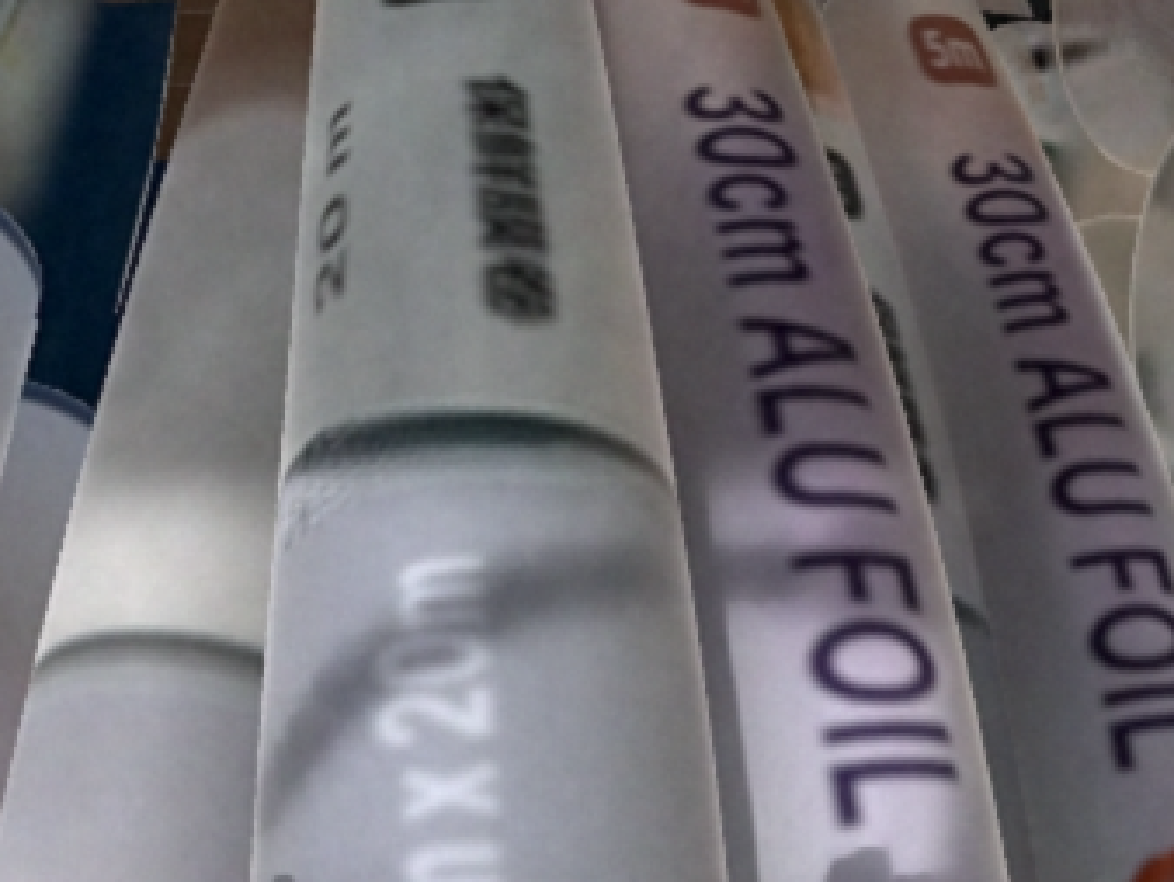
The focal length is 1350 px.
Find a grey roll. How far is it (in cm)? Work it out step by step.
Position in the image: (446, 404)
Opposite edges: (270, 581), (691, 581)
Apparent span = 691 - 270 = 421 px
True span ≈ 4.1 cm
Depth = focal length × true span / apparent span = 1350 × 4.1 / 421 = 13.1 cm
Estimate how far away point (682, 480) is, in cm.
15.3
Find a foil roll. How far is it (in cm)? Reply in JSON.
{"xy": [1009, 276], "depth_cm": 19.1}
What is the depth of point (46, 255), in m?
0.231
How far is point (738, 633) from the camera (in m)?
0.139
